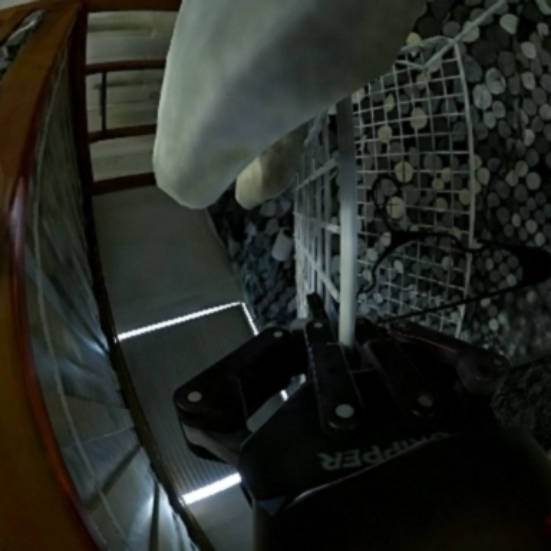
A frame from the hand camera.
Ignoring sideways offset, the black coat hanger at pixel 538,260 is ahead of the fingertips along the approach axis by 6 cm.
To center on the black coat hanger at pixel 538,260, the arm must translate right.
